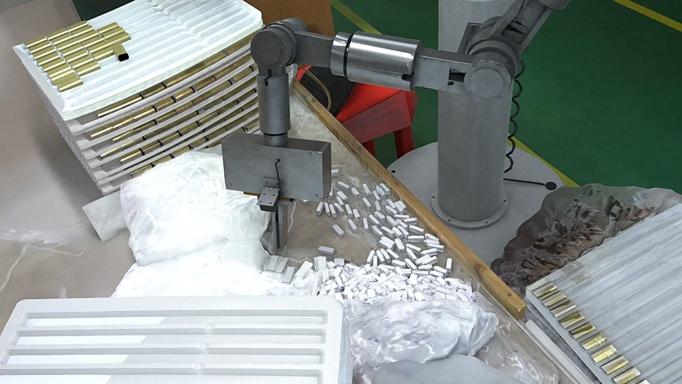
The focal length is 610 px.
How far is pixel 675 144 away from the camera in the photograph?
6.664 feet

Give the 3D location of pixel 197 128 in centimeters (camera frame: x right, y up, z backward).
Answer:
(-27.3, 12.1, -116.5)

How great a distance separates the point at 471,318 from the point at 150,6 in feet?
2.928

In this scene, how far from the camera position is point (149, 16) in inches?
47.23

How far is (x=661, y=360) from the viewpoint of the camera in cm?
101.9

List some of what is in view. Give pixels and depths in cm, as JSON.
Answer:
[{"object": "empty tray", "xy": [215, 327], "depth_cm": 68.6}]

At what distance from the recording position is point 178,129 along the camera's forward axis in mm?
1167

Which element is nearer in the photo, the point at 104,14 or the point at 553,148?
the point at 104,14

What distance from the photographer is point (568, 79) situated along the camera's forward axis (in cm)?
234.5

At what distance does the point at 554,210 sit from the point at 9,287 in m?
1.069

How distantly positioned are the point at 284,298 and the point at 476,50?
42.9cm

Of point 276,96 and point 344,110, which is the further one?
point 344,110

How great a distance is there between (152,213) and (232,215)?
0.129 meters

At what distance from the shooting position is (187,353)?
0.671m

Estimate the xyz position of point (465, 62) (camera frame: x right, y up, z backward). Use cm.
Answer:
(16.8, 17.5, -82.6)

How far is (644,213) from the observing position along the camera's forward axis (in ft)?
4.163

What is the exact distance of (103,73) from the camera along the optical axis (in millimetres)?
1078

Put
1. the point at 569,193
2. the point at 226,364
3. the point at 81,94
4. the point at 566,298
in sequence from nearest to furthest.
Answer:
the point at 226,364 → the point at 81,94 → the point at 566,298 → the point at 569,193
